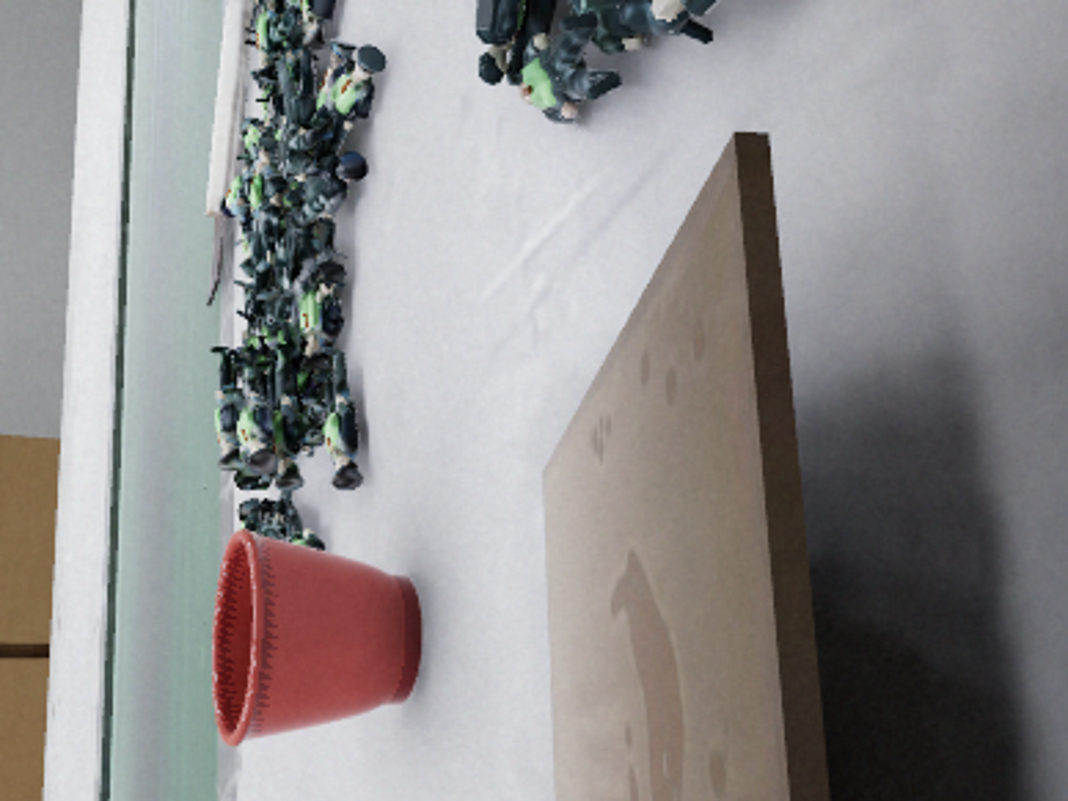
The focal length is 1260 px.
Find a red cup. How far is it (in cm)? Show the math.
Pixel: (356, 623)
Edges: (317, 550), (317, 725)
Size in the image = 725 - 550 = 175 px
Actual size ≈ 3.1 cm
Distance = focal length × actual size / size in the image = 1260 × 3.1 / 175 = 22.3 cm
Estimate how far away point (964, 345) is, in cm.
11.1
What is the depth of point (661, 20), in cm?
14.6
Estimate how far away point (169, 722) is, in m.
0.53
